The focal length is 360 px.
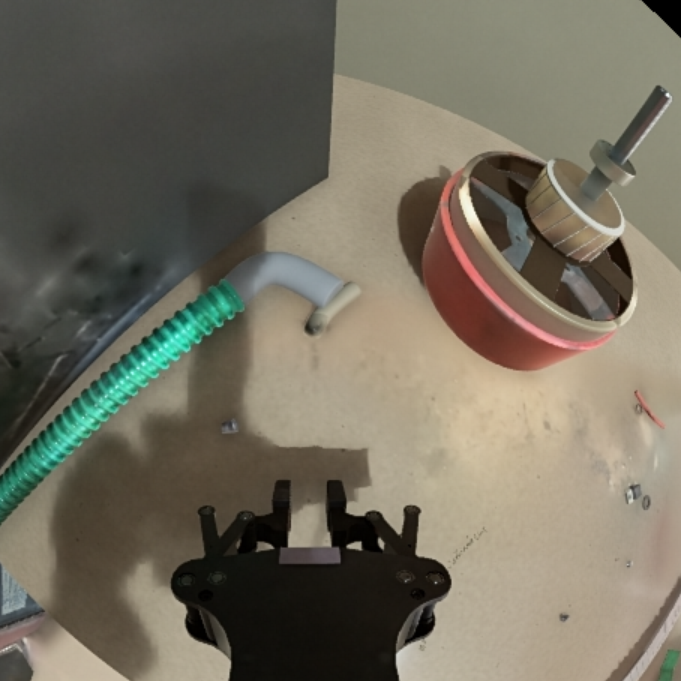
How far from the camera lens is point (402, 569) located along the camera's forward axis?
3.83 inches

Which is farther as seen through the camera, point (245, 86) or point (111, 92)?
point (245, 86)

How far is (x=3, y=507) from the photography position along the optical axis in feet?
0.45

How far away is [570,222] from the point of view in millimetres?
156

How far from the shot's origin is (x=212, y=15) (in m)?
0.11

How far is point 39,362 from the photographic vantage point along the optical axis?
16.0 cm

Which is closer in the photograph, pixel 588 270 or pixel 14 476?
pixel 14 476

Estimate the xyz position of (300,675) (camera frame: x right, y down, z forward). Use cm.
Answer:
(-0.7, 7.9, 5.7)

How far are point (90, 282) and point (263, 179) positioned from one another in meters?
0.13

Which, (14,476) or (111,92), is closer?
(111,92)

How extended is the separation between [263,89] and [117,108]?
0.09m

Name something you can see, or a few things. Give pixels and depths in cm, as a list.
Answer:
- spoked wheel (573, 219): 15.3 cm
- red cylindrical housing (443, 264): 21.3 cm
- green ribbed hose (90, 408): 17.0 cm

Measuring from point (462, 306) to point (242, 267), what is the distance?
138mm

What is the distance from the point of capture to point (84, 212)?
0.13 meters

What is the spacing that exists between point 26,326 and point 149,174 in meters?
0.10

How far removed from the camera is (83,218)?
0.14 m

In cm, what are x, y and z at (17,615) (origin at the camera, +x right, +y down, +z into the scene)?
(-89.5, 73.6, 46.3)

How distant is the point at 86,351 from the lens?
0.631 ft
